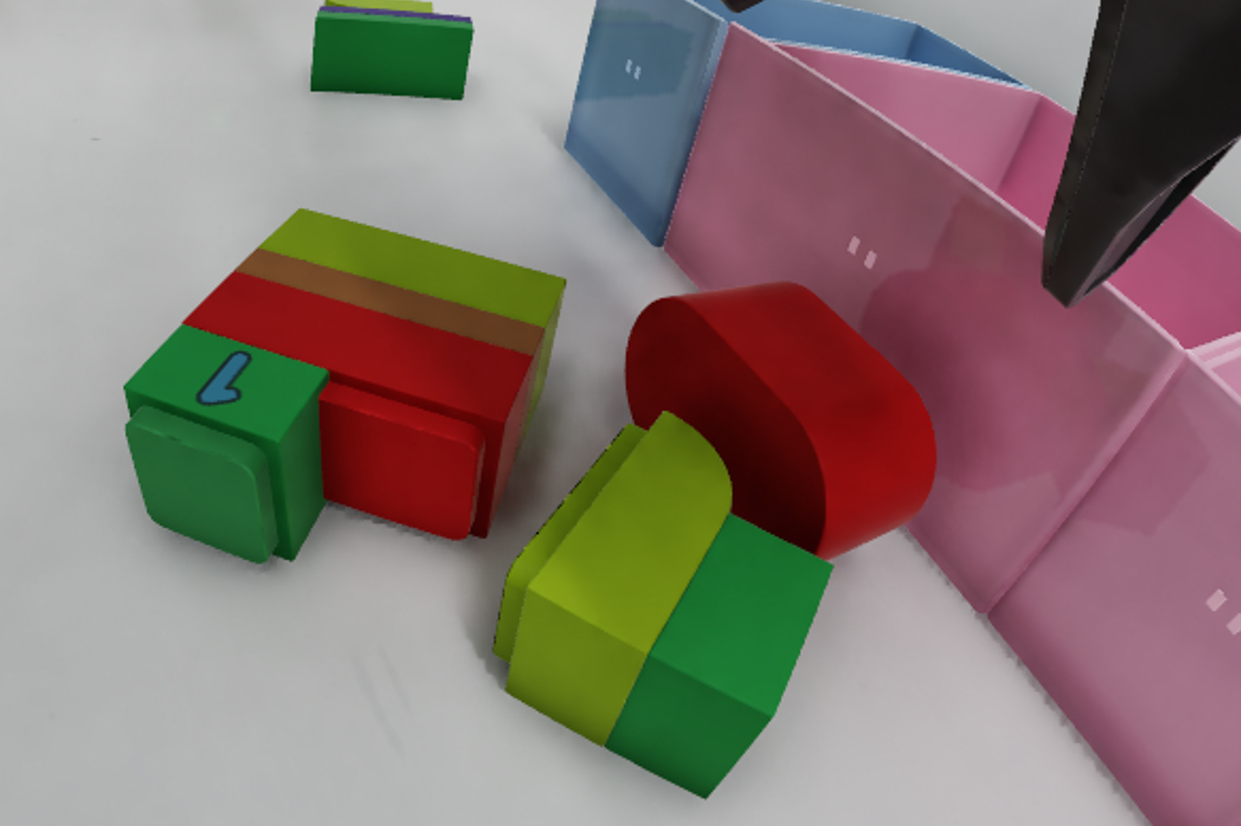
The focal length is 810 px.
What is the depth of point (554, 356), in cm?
20.1
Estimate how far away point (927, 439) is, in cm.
14.8
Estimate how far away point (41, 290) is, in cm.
16.9
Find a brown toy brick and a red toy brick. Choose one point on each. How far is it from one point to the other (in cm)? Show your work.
Brown toy brick: pixel (333, 284), depth ~ 15.0 cm
Red toy brick: pixel (439, 458), depth ~ 13.4 cm
Offset in the image plane ~ 4.2 cm
Depth offset = 15.0 - 13.4 = 1.6 cm
Distance = sqrt(offset in the image plane**2 + depth offset**2) = sqrt(4.2**2 + 1.6**2) = 4.5 cm
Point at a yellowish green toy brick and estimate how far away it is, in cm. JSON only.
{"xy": [477, 271], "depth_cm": 16.5}
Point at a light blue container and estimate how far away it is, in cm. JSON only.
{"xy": [667, 69], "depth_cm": 23.5}
